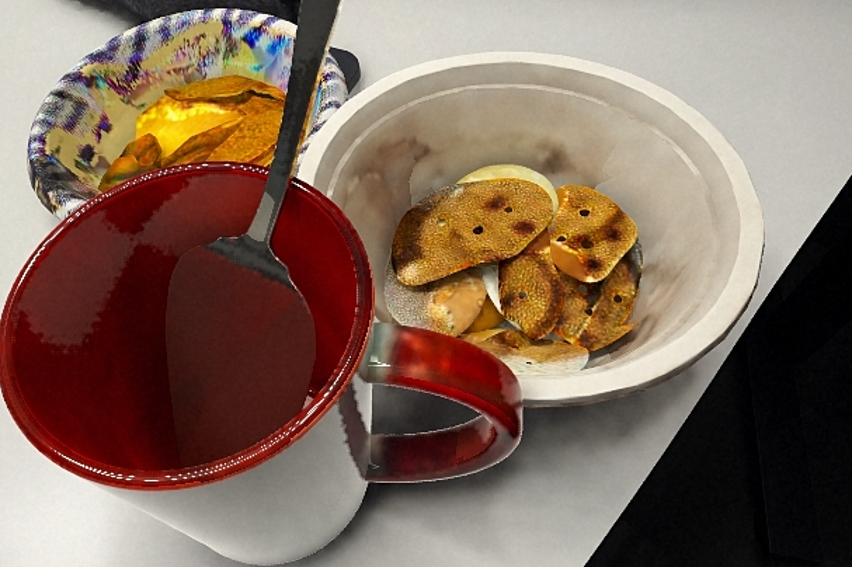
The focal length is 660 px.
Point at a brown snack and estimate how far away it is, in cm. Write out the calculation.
Position in the image: (470, 209)
Endpoints: (391, 248), (551, 200)
Apparent size = sqrt((551 - 391)^2 + (248 - 200)^2) = 167 px
True size: about 6.7 cm
Depth = focal length * true size / apparent size = 660 * 6.7 / 167 = 26.5 cm
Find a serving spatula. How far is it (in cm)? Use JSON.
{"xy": [240, 336], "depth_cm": 18.2}
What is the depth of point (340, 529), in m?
0.221
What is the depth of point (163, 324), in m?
0.210
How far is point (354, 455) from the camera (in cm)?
18.0
